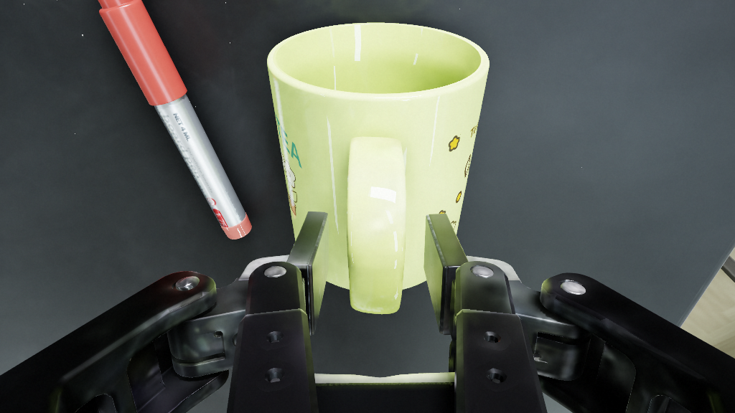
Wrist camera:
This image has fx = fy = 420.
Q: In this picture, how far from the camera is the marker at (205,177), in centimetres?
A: 22.8 centimetres
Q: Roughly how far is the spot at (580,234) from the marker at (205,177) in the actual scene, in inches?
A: 9.5 inches
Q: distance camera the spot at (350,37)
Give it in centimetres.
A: 19.5 centimetres
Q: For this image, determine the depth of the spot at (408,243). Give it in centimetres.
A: 17.2 centimetres
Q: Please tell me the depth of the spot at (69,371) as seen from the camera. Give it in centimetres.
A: 6.7 centimetres
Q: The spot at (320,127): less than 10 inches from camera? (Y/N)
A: Y
